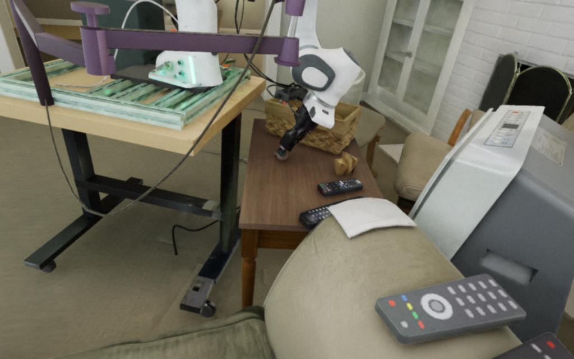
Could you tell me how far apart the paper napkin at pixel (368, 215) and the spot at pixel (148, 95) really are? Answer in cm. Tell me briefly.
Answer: Roughly 74.7 cm in a straight line.
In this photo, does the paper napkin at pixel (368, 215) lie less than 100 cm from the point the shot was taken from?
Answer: Yes.
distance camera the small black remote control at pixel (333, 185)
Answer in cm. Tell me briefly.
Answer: Roughly 92.8 cm.
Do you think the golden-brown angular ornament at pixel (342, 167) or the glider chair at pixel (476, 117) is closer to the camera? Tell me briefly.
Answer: The golden-brown angular ornament, I think.
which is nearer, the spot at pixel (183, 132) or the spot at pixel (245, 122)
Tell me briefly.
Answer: Looks like the spot at pixel (183, 132).
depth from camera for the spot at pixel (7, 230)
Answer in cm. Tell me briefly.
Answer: Looks like 150.0 cm.
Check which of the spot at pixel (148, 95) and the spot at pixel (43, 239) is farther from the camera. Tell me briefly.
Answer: The spot at pixel (43, 239), I'd say.
